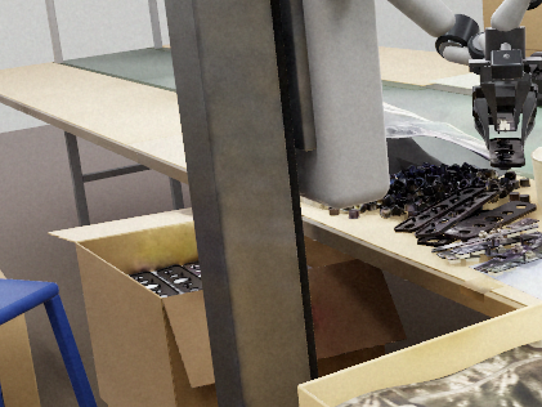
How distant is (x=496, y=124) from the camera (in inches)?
62.45

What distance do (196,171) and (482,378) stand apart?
471 millimetres

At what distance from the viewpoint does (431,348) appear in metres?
1.107

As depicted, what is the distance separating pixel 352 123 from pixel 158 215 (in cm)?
105.3

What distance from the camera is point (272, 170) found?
4.479 feet

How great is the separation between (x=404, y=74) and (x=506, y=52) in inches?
71.66

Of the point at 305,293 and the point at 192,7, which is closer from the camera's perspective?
the point at 192,7

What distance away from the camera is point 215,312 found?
1.432 meters

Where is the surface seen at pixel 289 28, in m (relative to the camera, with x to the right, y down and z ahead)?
(0.022, -0.209, 1.342)

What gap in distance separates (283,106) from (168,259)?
2.984 feet

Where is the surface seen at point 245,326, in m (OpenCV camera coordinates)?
(-0.032, 0.154, 1.388)

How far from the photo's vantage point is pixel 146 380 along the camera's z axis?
1945 millimetres

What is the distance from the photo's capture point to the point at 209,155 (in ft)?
4.388

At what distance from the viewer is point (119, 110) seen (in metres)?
3.220

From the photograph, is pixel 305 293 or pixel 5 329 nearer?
pixel 305 293

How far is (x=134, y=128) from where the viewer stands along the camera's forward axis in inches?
113.58
